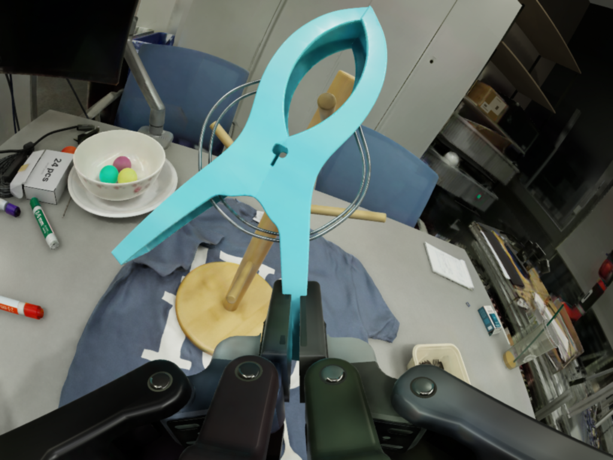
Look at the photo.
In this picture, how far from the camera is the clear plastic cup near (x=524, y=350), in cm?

54.6 cm.

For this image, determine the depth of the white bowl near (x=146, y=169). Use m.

0.472 m.

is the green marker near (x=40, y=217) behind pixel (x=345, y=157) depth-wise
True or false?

False.

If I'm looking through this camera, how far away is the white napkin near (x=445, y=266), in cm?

79.1 cm.

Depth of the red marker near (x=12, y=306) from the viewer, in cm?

19.4 cm.

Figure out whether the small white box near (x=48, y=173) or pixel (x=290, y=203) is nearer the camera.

Pixel (x=290, y=203).

